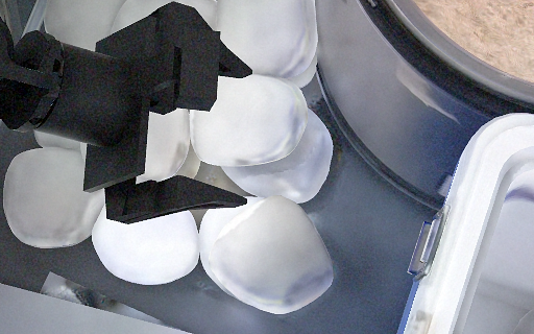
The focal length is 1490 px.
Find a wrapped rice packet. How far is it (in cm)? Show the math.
Position in the image: (268, 261)
Edges: (237, 213), (306, 305)
Apparent span = sqrt((306 - 237)**2 + (305 - 213)**2) = 115 px
Actual span ~ 9.6 cm
Depth = focal length * actual span / apparent span = 1490 * 9.6 / 115 = 124.4 cm
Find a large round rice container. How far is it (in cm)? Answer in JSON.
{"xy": [465, 68], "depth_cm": 102.4}
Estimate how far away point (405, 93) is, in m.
1.12
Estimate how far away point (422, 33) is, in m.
1.03
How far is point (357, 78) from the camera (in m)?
1.20
